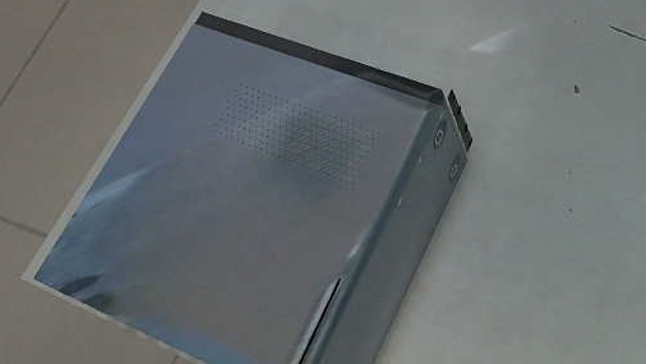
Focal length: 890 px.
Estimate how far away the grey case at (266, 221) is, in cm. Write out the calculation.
Physical span ~ 36.8 cm
Endpoints: (187, 354), (361, 62)
Apparent span = sqrt((361 - 187)**2 + (354 - 62)**2) = 340 px
Distance from the camera = focal length * physical span / apparent span = 890 * 36.8 / 340 = 96.3 cm
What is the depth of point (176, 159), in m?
1.010
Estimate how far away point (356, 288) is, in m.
0.908
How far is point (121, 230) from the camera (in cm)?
98.1
